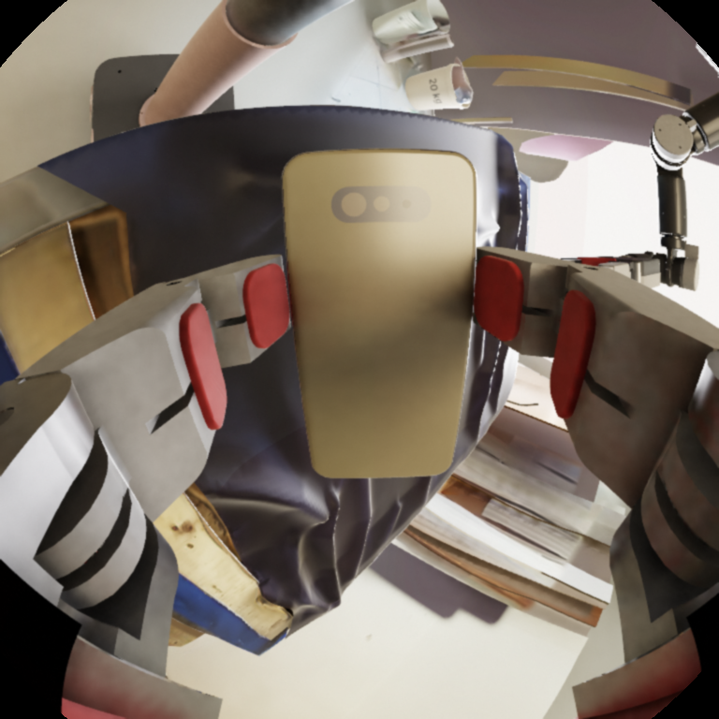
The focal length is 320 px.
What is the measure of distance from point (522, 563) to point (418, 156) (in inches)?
69.48

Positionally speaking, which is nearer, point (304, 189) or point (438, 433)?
point (304, 189)

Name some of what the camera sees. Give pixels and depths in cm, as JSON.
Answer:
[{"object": "gold-beige smartphone", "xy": [416, 230], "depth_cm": 12.1}]

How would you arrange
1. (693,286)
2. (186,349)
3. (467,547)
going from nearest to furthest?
(186,349)
(693,286)
(467,547)

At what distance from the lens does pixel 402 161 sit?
0.357 ft

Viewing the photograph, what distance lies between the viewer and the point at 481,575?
1.27 metres

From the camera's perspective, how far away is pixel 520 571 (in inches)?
47.93

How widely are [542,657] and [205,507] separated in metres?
1.71

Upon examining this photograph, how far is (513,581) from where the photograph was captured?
3.931 ft

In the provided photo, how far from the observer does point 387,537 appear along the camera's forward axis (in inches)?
23.97

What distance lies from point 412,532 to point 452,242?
1771mm

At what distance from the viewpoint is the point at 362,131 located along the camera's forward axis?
26.9 cm

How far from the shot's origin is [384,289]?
0.430 ft

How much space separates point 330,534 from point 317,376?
0.37m

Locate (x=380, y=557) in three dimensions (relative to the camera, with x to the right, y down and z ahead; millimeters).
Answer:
(114, 1068, 1493)

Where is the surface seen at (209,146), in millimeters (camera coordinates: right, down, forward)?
(-107, -152, 175)

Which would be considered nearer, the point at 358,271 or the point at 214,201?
the point at 358,271

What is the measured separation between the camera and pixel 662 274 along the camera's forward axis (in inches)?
15.43
